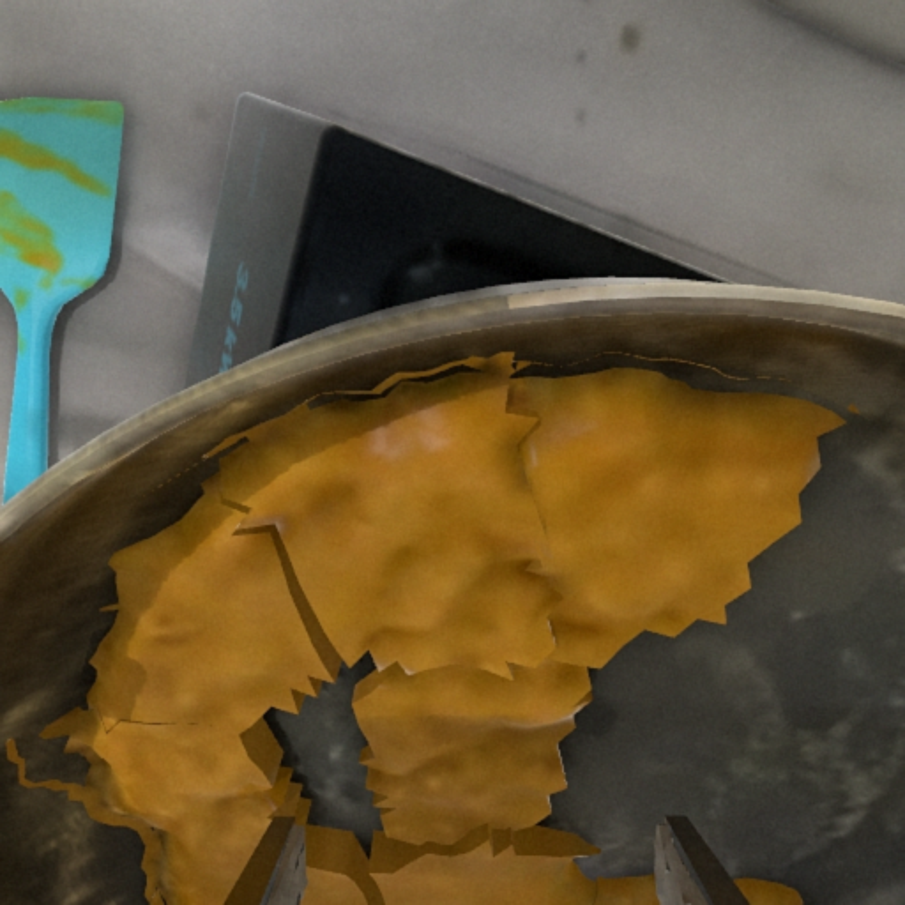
[INFO] range to the point at 80,258: 9.2 in
[INFO] range to the point at 60,695: 5.3 in
[INFO] range to the point at 476,695: 5.6 in
[INFO] the point at 60,695 sideways correction: 3.7 in left
